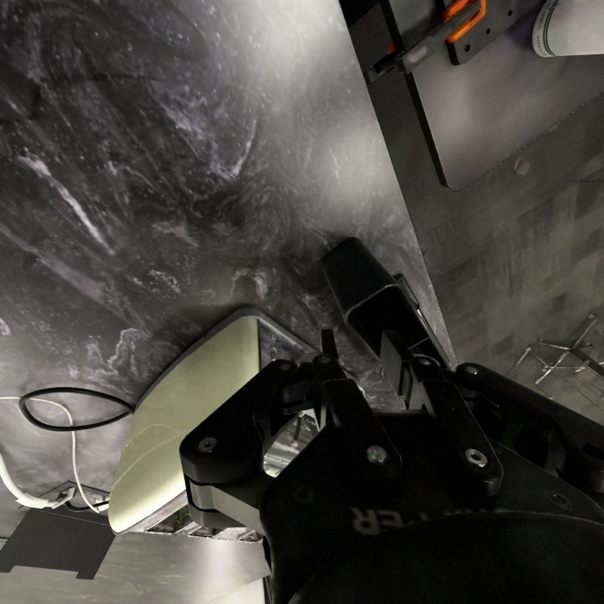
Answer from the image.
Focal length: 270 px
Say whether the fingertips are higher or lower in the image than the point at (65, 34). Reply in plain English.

In the image, the fingertips appear lower than the point at (65, 34).

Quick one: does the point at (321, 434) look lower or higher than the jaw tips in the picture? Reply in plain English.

In the picture, the point at (321, 434) appears lower than the jaw tips.

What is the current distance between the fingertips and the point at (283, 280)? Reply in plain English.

Distance is 19.0 centimeters.

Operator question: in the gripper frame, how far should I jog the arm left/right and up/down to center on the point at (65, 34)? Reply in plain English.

Move 20.6 centimeters to the left and 20.2 centimeters up.

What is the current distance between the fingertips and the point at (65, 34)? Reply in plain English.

Distance is 30.1 centimeters.

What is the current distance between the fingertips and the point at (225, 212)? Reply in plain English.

Distance is 20.1 centimeters.

